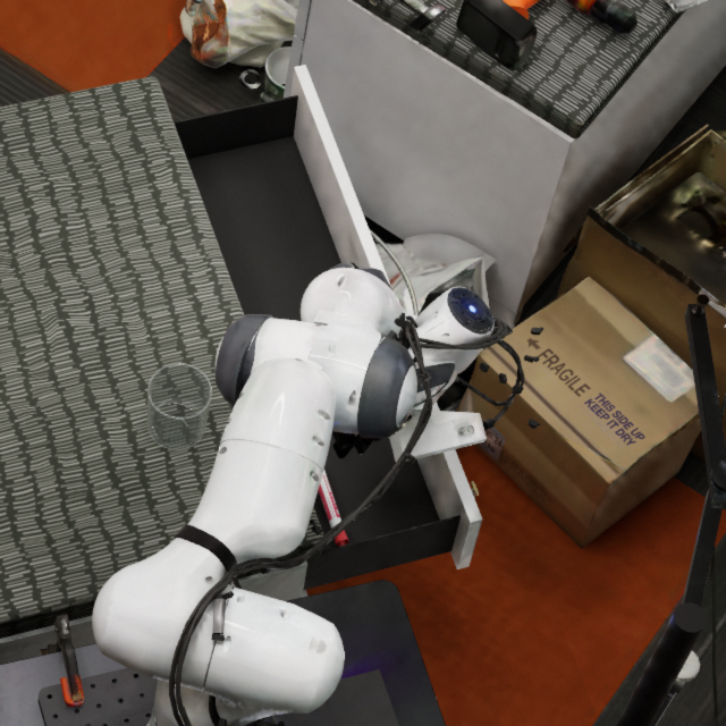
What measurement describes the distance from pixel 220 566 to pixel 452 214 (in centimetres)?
154.3

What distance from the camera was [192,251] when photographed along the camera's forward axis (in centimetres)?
355.6

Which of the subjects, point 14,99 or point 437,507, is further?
point 14,99

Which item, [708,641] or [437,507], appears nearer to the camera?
[437,507]

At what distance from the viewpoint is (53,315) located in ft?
11.424

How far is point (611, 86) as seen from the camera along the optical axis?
12.497 feet

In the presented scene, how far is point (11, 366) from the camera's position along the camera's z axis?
11.278 ft

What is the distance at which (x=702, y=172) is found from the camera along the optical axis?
4206mm

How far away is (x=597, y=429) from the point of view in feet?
12.901

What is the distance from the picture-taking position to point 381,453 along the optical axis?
11.949 feet

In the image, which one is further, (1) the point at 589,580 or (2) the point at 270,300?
(1) the point at 589,580

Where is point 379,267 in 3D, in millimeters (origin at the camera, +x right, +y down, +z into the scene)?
(23, -131, 3641)

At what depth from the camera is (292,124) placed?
3873 mm

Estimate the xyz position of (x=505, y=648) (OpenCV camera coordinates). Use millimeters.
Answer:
(212, 425, 3961)

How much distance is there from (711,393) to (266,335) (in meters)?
0.540

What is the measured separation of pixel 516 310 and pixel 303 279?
52.5 cm

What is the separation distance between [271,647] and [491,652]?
4.494 ft
